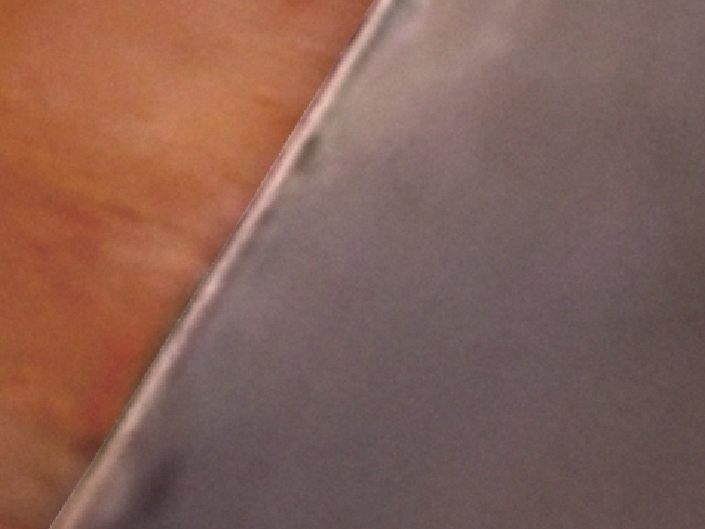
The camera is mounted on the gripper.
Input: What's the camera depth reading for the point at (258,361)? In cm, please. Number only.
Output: 13
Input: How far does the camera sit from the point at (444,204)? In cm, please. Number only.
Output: 13
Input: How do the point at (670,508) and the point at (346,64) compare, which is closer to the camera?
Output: point at (670,508)
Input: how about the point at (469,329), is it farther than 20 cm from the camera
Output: No.
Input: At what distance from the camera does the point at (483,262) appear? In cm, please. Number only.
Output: 13
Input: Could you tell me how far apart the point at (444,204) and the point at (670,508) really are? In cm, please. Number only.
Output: 4
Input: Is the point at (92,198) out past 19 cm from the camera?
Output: No.
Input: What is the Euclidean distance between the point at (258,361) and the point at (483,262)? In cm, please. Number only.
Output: 3
